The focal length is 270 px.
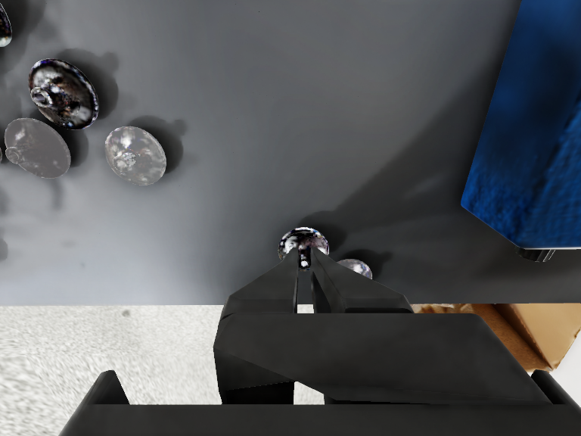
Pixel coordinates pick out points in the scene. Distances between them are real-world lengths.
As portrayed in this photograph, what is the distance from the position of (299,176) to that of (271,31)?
68 millimetres

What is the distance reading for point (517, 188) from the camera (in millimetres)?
112

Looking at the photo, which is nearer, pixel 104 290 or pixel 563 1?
pixel 563 1

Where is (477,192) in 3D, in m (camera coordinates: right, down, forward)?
(0.095, -0.013, 0.136)

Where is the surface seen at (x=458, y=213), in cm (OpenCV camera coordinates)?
(9.9, -0.2, 15.8)

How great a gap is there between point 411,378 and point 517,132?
0.11 m

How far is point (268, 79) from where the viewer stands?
12.7 cm

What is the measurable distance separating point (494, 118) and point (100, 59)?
18.4 cm

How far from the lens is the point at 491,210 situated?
126mm

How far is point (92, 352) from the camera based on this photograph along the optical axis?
1355 millimetres

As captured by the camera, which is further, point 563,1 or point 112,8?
point 112,8

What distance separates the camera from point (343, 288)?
8.3cm

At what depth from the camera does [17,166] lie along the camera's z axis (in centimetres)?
14.6

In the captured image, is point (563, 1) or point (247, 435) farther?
point (563, 1)

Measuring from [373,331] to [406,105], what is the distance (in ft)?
0.37

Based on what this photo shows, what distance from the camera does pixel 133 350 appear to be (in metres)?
1.35

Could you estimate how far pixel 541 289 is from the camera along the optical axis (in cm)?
18.4

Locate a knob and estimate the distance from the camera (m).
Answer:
(57, 100), 0.117 m
